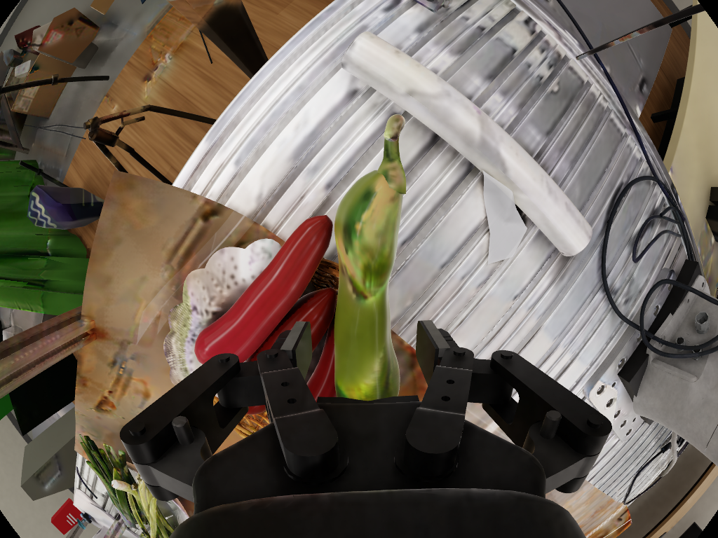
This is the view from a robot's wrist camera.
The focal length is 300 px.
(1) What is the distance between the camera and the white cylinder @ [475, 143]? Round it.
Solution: 8 inches.
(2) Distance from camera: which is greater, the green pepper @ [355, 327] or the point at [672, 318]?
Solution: The point at [672, 318].
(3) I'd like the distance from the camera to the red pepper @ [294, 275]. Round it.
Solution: 8 inches.
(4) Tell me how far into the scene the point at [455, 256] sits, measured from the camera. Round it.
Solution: 10 inches.
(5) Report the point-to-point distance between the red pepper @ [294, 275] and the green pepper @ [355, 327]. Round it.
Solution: 2 inches.
